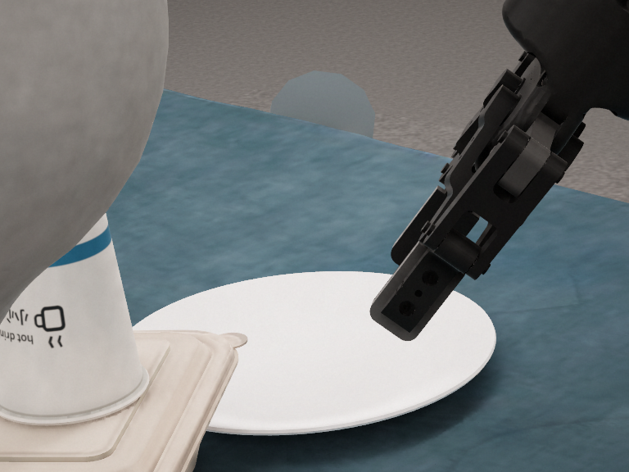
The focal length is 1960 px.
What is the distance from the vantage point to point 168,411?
84.9 centimetres

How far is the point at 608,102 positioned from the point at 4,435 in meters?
0.29

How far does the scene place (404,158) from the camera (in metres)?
1.34

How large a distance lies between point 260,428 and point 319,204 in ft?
1.19

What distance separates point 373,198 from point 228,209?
95 mm

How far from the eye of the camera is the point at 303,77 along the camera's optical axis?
8.376 ft

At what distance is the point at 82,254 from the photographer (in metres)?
0.82

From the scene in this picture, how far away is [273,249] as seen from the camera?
3.942ft

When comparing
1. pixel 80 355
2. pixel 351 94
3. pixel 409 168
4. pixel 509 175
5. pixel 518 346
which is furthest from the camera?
pixel 351 94

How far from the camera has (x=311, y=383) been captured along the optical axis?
1.00m

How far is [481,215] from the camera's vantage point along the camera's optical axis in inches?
28.58

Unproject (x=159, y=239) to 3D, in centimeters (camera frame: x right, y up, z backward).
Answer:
(-9.8, -0.2, -123.5)

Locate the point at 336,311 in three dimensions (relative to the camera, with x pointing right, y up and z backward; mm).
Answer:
(12, -42, -1082)

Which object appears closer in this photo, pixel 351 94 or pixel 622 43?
pixel 622 43

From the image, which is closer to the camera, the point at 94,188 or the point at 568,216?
the point at 94,188

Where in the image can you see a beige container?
(192, 462)

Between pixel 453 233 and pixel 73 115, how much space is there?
0.39m

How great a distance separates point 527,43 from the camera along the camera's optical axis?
2.426 ft
